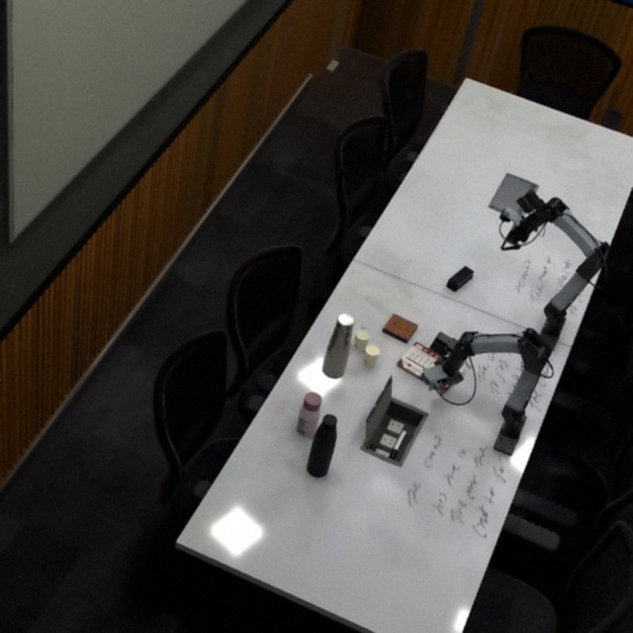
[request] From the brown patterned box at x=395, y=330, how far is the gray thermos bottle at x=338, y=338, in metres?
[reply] 0.39
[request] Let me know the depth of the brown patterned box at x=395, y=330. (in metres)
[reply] 4.64
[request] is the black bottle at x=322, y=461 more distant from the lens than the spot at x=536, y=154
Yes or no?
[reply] no
